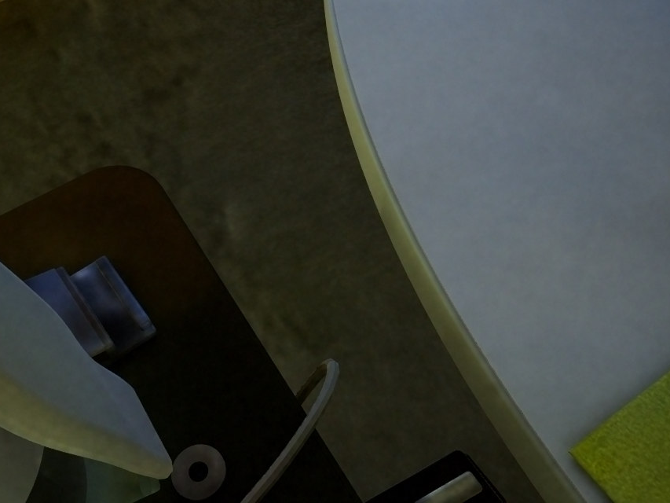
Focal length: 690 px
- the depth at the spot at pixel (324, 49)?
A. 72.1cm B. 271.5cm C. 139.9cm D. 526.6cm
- C
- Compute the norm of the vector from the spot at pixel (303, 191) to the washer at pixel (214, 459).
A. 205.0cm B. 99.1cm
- B
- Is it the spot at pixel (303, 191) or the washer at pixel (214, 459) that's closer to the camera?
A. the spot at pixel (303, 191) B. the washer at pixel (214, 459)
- B
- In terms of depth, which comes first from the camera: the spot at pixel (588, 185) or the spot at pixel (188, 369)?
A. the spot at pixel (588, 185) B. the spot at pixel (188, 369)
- B
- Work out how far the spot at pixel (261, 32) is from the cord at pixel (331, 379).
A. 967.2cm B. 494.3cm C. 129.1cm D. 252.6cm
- C
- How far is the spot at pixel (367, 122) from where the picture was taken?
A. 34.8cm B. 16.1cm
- A
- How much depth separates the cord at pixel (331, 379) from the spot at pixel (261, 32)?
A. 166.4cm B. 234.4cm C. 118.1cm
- C
